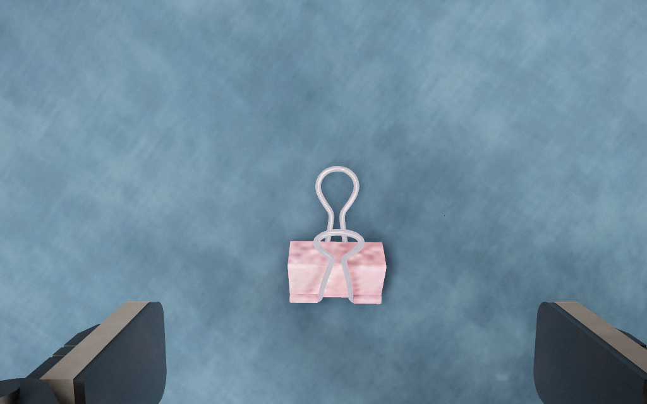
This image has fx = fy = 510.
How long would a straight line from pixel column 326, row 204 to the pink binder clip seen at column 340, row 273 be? 2.3 centimeters
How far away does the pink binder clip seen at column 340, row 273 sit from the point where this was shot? Around 16.5 centimeters.
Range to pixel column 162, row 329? 11.2 centimeters.
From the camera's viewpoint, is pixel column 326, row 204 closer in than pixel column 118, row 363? No.
